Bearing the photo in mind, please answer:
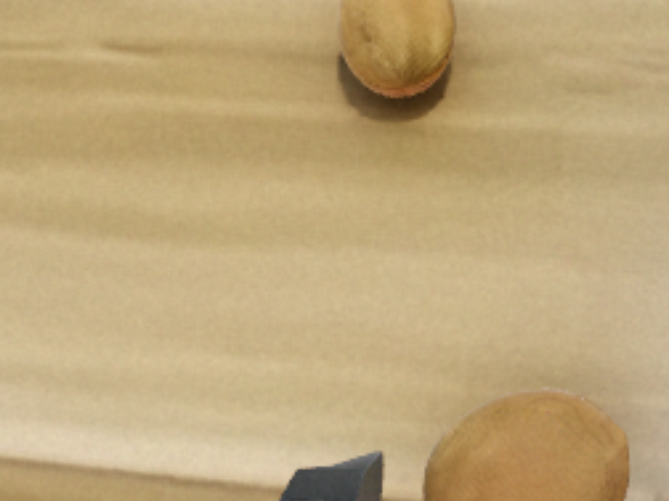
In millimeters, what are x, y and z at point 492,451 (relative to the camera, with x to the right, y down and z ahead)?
(31, 39, 216)

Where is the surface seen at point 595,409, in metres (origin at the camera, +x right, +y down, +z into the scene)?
(0.053, 0.033, 0.225)

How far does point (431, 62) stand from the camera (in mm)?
283

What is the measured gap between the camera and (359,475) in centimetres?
19.3

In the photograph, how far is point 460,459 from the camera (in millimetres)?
220

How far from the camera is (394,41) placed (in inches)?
11.00

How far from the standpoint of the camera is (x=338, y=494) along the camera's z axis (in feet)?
0.60

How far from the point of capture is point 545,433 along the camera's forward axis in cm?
21.5

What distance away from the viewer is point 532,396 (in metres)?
0.22

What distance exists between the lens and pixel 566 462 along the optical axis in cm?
21.3

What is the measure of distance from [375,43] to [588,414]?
0.11 metres
